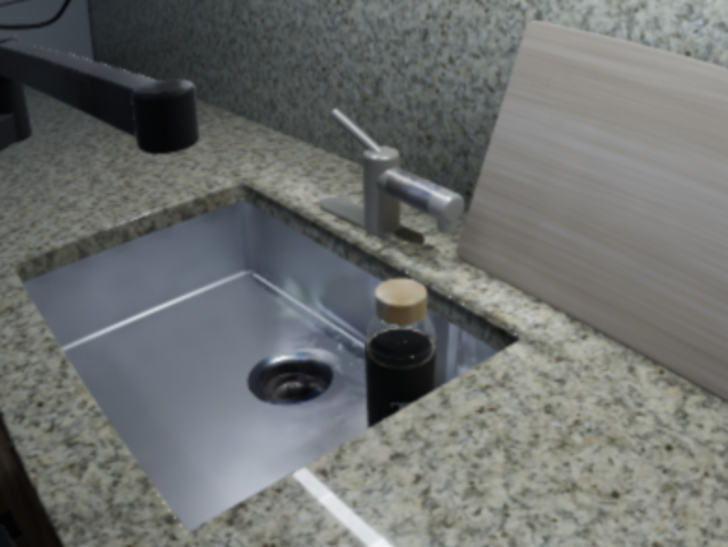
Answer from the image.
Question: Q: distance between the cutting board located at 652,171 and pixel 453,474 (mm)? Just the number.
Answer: 359

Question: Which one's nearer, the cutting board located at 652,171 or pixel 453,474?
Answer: pixel 453,474

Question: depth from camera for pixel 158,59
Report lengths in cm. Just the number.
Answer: 164.4

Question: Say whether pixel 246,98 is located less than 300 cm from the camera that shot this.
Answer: Yes

